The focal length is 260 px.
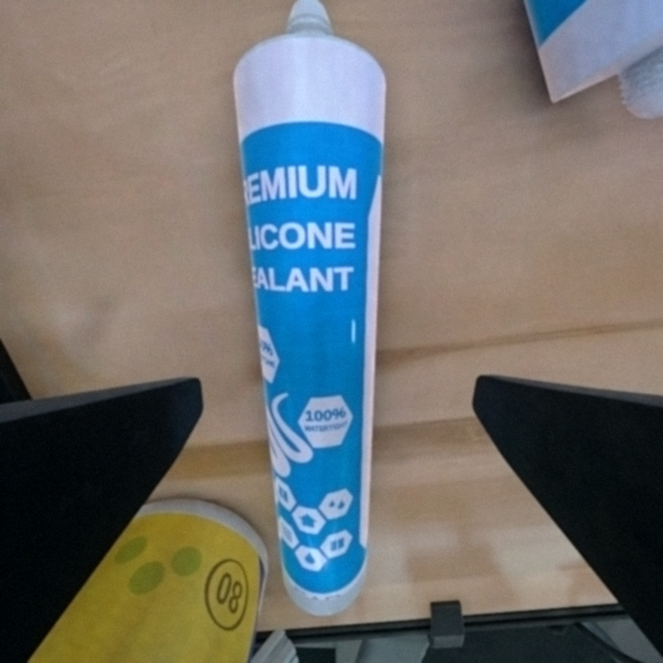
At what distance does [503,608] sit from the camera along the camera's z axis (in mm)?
199

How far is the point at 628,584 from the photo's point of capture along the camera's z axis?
0.035m

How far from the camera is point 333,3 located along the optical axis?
0.312 ft

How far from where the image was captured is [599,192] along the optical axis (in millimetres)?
114

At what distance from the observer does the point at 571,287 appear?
0.127 meters

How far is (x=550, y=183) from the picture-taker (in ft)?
0.371

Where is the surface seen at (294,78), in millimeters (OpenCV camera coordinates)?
(-9, -62, 63)

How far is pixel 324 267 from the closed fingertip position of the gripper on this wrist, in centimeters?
3.5

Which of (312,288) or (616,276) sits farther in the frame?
(616,276)

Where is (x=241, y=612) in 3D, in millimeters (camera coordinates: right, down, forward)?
(-47, 146, 134)

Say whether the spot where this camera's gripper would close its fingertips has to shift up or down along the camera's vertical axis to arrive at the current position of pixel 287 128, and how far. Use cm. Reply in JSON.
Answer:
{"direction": "up", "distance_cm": 6.8}

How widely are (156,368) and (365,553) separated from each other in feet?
0.480

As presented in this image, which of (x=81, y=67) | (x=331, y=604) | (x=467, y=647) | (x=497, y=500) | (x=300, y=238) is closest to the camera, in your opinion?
(x=300, y=238)

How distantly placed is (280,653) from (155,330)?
0.257 metres

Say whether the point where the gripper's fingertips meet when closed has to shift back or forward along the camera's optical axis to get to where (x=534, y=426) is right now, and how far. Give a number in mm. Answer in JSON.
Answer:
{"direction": "back", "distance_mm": 22}

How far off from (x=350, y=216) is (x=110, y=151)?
11.3 centimetres

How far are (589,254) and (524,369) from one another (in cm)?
6.3

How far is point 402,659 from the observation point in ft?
1.245

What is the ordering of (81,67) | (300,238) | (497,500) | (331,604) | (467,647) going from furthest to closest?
1. (467,647)
2. (497,500)
3. (331,604)
4. (81,67)
5. (300,238)

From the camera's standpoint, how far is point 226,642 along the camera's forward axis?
0.120m

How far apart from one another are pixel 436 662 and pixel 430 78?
3.264 feet

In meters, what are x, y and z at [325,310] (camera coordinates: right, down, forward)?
(-0.002, -0.007, 0.081)

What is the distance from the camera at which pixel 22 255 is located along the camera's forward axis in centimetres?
12.1

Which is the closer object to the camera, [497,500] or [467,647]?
[497,500]

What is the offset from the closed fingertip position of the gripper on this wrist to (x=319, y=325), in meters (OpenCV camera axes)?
(-0.006, -0.017, 0.011)

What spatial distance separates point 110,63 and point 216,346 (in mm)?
120

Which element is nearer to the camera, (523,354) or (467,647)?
(523,354)
